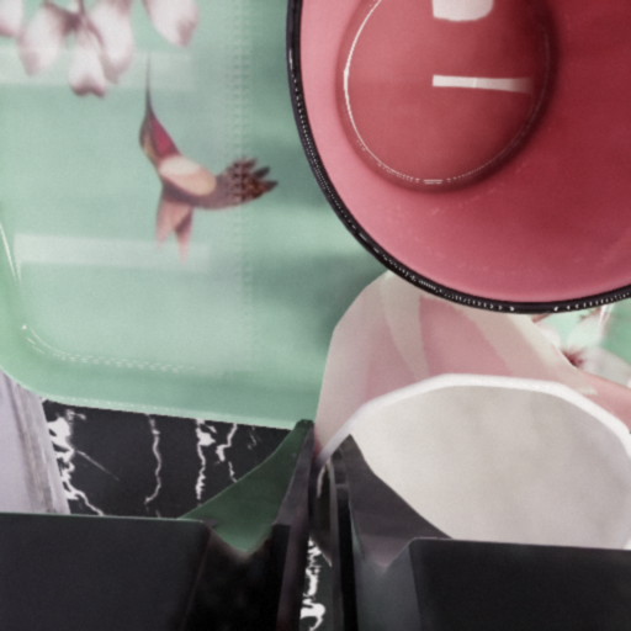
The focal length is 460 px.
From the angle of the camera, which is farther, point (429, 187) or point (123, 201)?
point (123, 201)

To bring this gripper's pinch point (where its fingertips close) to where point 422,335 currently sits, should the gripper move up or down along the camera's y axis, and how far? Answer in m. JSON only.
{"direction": "up", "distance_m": 0.026}

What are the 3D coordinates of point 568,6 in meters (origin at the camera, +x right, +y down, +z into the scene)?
(0.079, -0.096, 0.144)

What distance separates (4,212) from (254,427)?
159 millimetres

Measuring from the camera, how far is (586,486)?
0.13m

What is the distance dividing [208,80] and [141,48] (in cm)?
2.8

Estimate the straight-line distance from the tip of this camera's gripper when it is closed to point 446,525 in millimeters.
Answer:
62

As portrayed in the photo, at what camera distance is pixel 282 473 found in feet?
0.32

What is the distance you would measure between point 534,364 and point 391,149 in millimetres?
107

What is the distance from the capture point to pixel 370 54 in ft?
0.54

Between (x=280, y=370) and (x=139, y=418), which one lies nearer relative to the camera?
(x=280, y=370)

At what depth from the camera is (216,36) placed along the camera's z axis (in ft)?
0.57

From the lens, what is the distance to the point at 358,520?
7.8 cm

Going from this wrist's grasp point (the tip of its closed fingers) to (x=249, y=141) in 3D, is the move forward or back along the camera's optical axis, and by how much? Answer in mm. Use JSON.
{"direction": "forward", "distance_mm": 52}

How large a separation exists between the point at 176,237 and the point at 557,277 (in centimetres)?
16.2

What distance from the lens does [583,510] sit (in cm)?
13.0

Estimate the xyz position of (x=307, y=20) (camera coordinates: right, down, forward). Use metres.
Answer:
(-0.001, -0.048, 0.075)

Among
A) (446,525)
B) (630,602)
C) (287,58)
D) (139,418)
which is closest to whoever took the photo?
(630,602)

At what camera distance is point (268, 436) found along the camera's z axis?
0.839ft

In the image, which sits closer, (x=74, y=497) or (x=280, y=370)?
(x=280, y=370)

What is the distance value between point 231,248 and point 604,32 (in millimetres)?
152

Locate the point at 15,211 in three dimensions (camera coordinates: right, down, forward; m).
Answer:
(-0.136, -0.047, 0.208)

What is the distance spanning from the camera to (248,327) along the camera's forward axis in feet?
0.73

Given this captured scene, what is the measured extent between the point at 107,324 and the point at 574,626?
234 millimetres

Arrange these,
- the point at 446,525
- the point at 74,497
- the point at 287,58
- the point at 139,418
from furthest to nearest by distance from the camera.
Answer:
the point at 74,497 > the point at 139,418 > the point at 446,525 > the point at 287,58

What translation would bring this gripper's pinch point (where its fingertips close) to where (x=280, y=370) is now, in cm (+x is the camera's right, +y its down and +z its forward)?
(-2.0, -0.4, 9.7)

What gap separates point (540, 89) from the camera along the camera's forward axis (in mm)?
166
